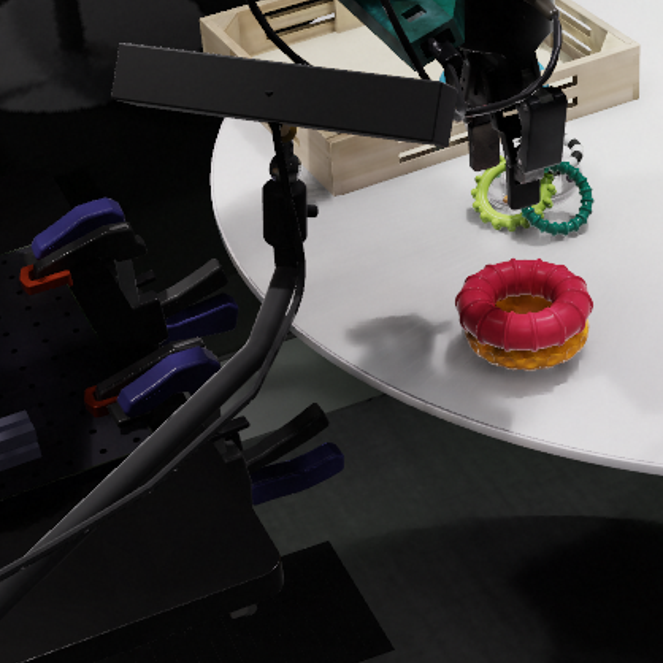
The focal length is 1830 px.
The distance from the camera to the red ring at (505, 284) is 1.32 meters.
The red ring at (505, 284) is roughly 0.10 meters across.
